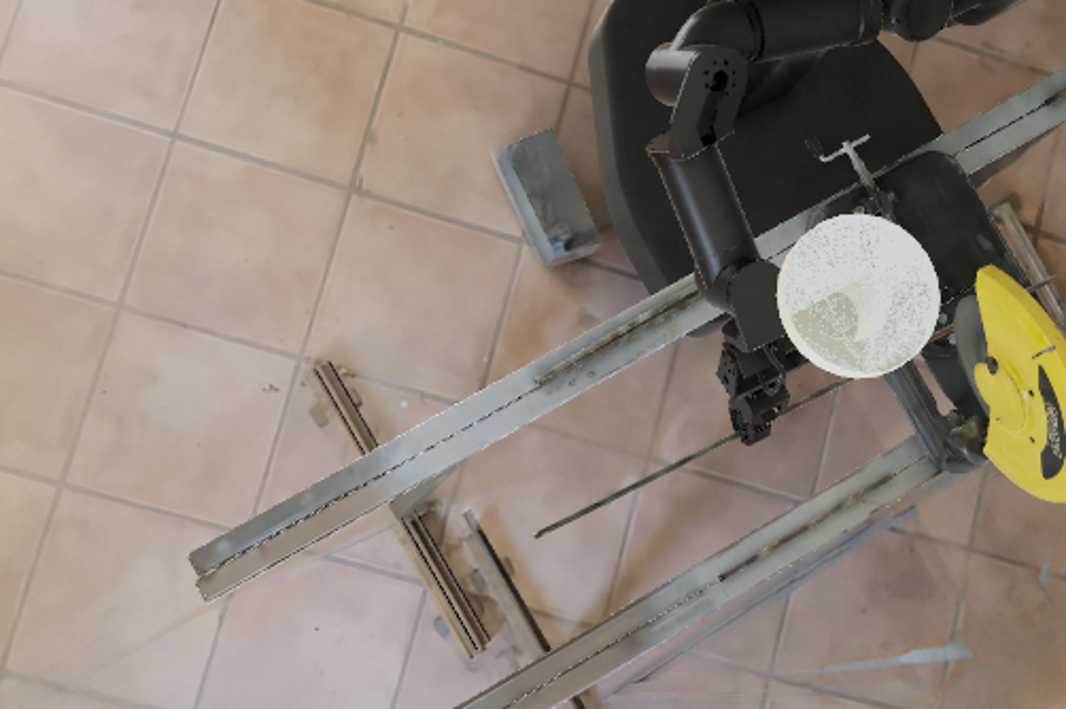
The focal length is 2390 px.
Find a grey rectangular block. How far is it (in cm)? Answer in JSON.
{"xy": [553, 202], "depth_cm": 411.5}
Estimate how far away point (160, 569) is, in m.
3.851
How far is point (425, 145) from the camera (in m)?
4.158
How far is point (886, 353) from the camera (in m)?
1.306
